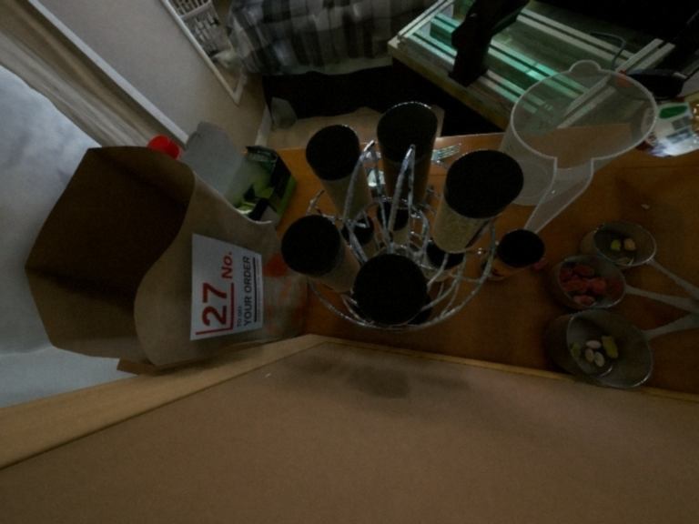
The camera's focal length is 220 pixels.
How much more remote from the camera is pixel (479,327) than the wire spice rack at (395,200) in m? Leave out the unit.
=> 0.202
Measure the clear measuring cup at (557,111) to the paper bag at (157,297), straight line. Use m. Leave out the unit.
=> 0.500
The clear measuring cup at (557,111) further away than the paper bag at (157,297)?
=> Yes
Kindly provide the distance between the wire spice rack at (395,200) and pixel (329,325). Use m. Leave out the unit.
=> 0.292
Camera distance of pixel (329,325) in m? Leave out the unit.
=> 0.374
Give me the range from the camera to pixel (643,236). Use m. Leave out the unit.
=> 0.291
Camera-to-pixel (243,384) range in m? Leave out the unit.
=> 0.140
